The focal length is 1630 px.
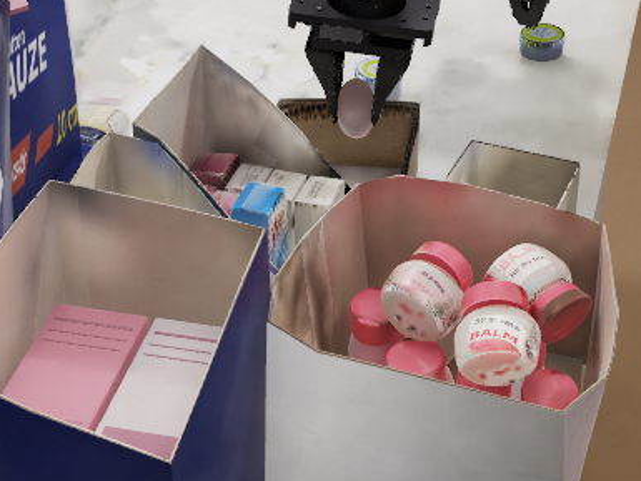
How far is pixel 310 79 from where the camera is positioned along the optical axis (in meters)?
1.42

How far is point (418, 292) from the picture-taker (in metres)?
0.83

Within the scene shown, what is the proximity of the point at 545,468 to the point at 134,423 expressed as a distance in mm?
191

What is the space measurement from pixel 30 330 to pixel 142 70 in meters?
0.65

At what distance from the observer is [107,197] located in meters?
0.80

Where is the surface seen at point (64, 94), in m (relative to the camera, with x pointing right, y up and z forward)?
(-0.159, 0.091, 1.005)

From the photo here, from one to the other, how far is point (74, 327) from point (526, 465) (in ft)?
0.76

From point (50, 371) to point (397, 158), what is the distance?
56.4 cm

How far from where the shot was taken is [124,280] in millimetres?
837

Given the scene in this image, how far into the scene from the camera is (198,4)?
1541 mm

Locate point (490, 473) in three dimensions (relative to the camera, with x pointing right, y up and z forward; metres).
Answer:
(0.080, -0.109, 0.765)

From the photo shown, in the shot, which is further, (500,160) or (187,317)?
(500,160)

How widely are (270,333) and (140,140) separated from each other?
0.696 ft

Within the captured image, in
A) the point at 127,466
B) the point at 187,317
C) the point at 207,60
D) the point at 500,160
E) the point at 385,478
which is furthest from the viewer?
the point at 500,160

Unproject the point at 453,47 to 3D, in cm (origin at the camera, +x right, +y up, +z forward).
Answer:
(11.8, 17.1, 146.2)

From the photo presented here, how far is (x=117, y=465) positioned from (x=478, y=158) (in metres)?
0.58

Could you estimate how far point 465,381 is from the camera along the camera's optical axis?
809mm

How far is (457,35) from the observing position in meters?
1.48

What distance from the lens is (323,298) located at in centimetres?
86.1

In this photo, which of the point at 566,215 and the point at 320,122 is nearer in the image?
the point at 566,215

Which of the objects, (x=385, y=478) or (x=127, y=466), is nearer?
(x=127, y=466)

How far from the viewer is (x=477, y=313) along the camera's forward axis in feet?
2.66

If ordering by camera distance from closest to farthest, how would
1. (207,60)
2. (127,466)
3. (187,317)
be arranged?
(127,466) → (187,317) → (207,60)
